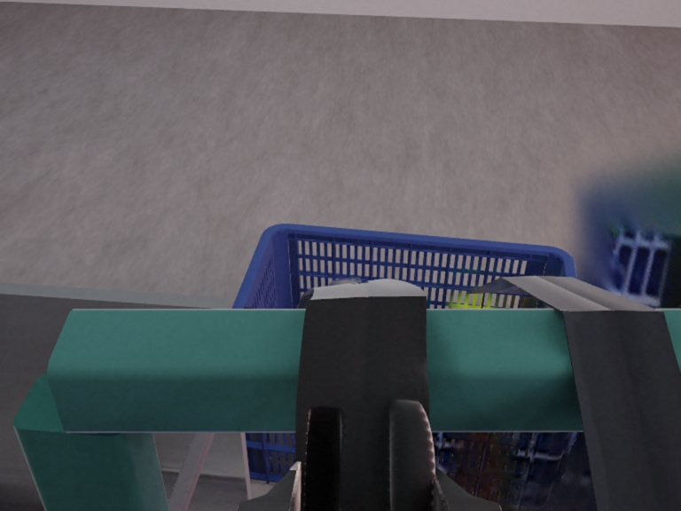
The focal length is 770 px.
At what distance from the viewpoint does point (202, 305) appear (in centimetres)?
69.0

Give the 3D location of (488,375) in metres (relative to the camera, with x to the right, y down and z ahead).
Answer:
(0.043, 0.035, 0.224)

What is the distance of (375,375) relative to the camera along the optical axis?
19.8 centimetres

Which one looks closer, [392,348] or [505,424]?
[392,348]

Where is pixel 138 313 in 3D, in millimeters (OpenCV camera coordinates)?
(-63, 18, 241)

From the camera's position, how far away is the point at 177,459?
2.699 feet

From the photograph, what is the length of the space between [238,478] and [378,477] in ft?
2.226

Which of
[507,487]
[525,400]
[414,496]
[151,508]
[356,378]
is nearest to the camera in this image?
[414,496]

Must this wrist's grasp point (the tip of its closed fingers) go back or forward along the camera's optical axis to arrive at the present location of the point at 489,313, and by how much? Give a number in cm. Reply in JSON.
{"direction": "forward", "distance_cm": 4.3}

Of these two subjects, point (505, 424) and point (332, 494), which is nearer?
point (332, 494)

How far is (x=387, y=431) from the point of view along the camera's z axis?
0.193m

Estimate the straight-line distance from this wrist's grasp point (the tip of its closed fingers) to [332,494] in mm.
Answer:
12

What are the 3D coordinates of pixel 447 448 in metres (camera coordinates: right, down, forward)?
(0.181, 0.327, 1.299)

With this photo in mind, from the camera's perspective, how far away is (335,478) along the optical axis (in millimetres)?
204

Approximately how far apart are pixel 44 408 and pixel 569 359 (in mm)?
166

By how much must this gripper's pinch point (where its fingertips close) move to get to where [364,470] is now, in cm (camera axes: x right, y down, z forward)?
(0.0, -0.1, -0.6)

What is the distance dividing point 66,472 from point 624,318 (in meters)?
0.185

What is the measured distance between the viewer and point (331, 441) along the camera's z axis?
20.6cm

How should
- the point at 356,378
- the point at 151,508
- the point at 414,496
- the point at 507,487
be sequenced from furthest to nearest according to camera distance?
the point at 507,487 → the point at 151,508 → the point at 356,378 → the point at 414,496

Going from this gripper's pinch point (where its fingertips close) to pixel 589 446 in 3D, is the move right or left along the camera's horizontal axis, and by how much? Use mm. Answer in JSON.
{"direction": "right", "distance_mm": 62}

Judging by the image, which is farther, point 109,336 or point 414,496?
point 109,336

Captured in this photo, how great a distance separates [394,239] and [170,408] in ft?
4.281

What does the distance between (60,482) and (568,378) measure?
16.8cm

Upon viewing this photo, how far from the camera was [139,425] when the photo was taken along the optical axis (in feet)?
0.770

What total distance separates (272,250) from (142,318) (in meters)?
1.311

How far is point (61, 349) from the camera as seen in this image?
0.228 m

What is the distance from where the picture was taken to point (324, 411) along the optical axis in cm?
20.1
